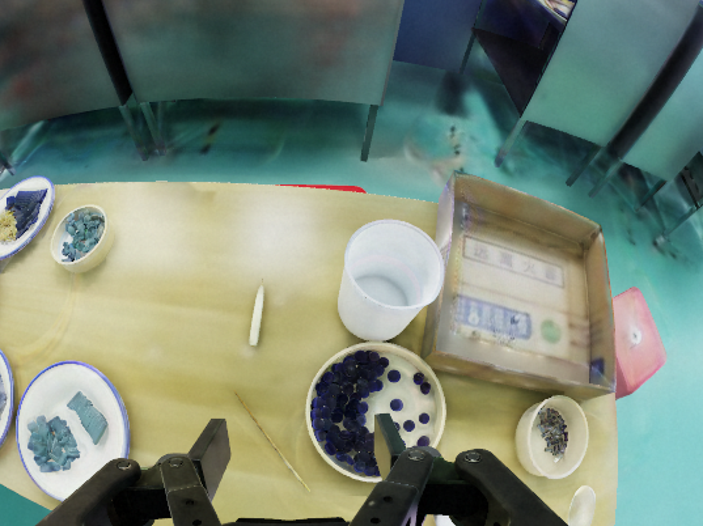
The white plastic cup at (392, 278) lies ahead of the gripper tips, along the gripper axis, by 36.5 centimeters.
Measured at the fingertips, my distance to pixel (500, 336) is 43.5 centimeters.
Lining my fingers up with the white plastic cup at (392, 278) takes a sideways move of 12.0 centimeters to the right.
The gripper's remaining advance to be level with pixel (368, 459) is 23.1 centimeters.
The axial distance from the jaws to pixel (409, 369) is 30.6 centimeters.
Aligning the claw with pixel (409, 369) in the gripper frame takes 13.6 centimeters to the right and 7.2 centimeters down.
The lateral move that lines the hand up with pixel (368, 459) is 7.3 centimeters to the right.
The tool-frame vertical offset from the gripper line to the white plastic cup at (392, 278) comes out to 5.1 centimeters up.
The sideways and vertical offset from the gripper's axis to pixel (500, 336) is 28.8 centimeters to the right and 3.4 centimeters down.
